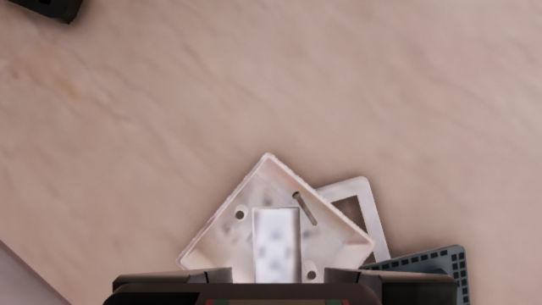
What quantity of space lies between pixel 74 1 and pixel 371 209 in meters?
0.249

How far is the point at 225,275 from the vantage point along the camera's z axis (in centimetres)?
13.4

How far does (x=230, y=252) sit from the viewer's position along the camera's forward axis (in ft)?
0.712

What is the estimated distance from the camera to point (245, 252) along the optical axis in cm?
21.7

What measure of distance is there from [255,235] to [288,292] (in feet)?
0.453

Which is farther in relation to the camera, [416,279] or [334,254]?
[334,254]

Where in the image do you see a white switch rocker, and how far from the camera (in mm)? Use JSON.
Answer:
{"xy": [275, 268], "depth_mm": 215}

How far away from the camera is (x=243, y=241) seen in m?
0.217

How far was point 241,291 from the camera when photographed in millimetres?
80

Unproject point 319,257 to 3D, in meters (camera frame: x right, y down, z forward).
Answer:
(0.033, 0.073, 0.218)

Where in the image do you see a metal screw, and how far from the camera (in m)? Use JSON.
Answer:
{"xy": [307, 212], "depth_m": 0.213}

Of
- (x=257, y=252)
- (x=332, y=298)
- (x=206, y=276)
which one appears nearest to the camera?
(x=332, y=298)

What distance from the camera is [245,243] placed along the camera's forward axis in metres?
0.217

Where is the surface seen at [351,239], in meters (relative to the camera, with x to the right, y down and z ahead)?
(0.055, 0.059, 0.216)

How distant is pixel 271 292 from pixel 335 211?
0.114 metres

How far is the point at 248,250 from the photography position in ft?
0.712

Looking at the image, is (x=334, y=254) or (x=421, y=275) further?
(x=334, y=254)

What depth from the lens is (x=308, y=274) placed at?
7.96 inches

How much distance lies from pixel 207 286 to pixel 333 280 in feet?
0.240
